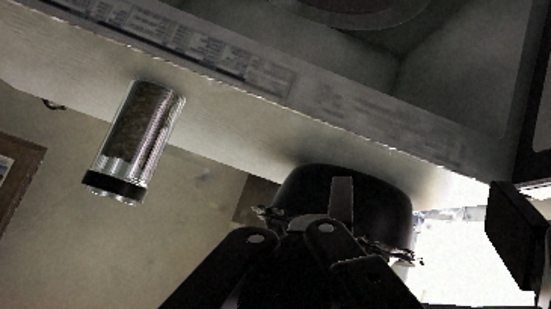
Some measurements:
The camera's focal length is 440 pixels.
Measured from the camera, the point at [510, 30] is 36.5 centimetres away.
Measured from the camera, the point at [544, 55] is 32.0 centimetres away.
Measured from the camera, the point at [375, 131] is 30.8 centimetres away.
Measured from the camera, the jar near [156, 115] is 34.5 centimetres away.
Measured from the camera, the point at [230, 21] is 65.9 centimetres away.
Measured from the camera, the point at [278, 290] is 11.8 centimetres away.
